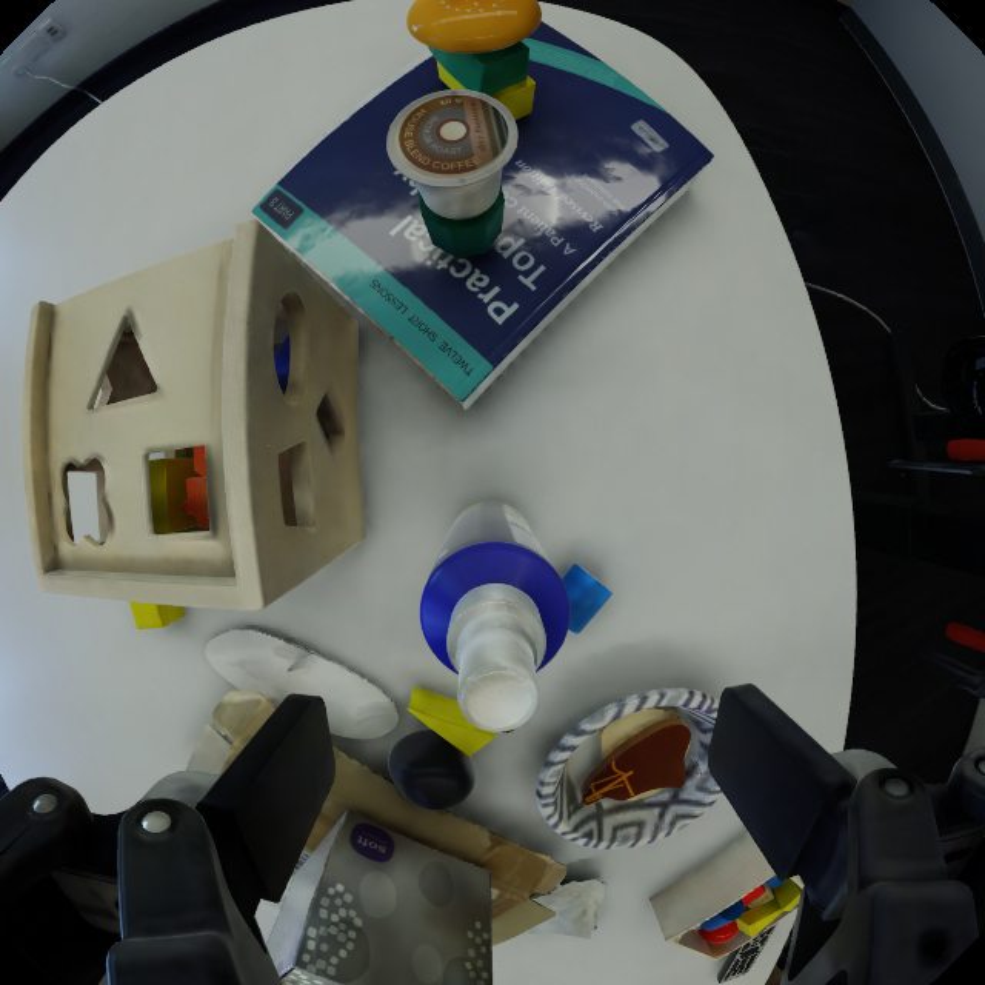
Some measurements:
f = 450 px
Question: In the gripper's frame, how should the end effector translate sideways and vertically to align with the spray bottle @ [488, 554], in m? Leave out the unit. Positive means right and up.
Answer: [-0.008, 0.025]

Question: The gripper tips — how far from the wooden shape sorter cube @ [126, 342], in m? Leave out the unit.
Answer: 0.279

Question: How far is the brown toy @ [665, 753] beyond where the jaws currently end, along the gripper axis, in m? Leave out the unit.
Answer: 0.172

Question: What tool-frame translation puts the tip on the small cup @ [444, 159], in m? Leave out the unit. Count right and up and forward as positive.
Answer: [-0.024, 0.162, 0.053]

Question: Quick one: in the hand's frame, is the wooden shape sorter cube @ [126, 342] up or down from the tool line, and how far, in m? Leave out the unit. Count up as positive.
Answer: 0.127

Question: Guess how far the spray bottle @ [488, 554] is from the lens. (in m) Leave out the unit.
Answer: 0.140

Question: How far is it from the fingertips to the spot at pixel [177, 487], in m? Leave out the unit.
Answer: 0.247

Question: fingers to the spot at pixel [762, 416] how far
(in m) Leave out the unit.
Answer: 0.280

